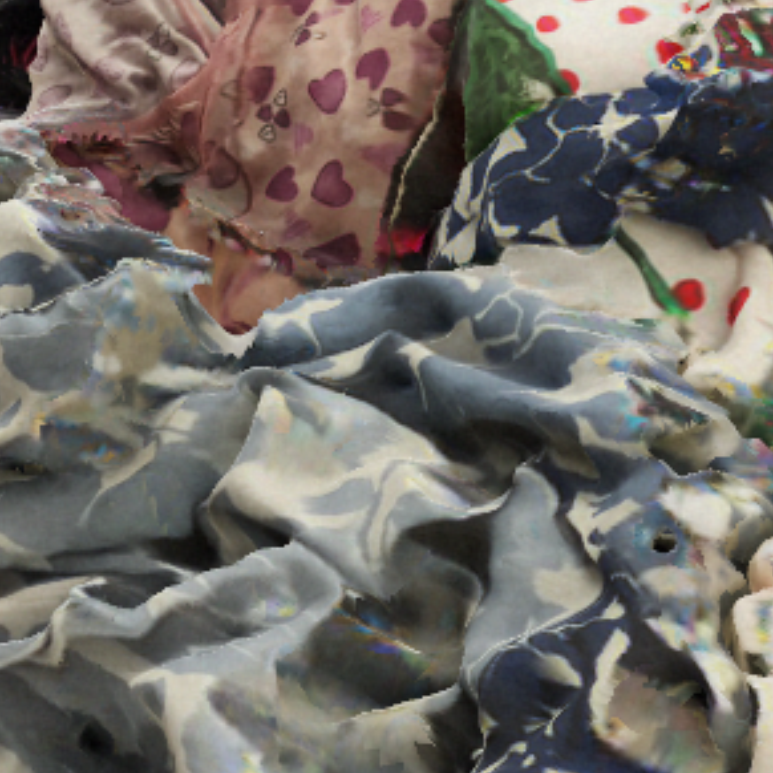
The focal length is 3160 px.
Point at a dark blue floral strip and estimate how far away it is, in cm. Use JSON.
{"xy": [572, 173], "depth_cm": 106.7}
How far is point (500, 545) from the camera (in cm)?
99.0
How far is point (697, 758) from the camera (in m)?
0.954
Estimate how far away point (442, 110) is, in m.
1.125
